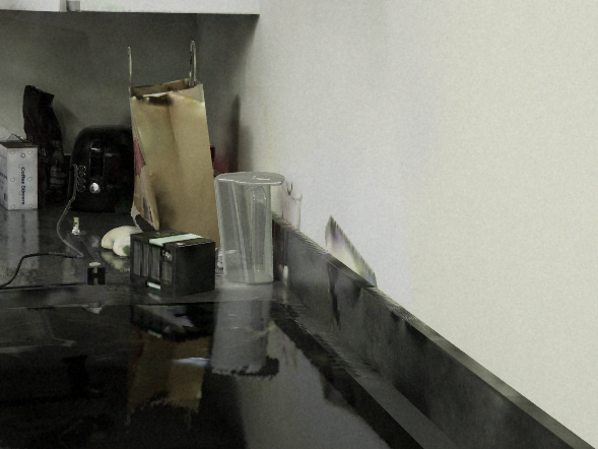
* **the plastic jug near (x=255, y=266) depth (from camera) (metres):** 2.2
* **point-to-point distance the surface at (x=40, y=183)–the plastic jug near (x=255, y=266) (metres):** 0.9
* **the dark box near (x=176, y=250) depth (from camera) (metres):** 2.0
